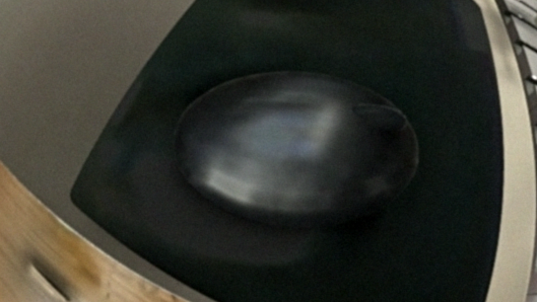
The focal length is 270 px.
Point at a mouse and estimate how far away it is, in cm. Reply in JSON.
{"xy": [255, 135], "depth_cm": 7.7}
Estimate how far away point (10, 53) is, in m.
0.157
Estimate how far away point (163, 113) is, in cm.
11.8
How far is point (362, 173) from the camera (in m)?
0.075
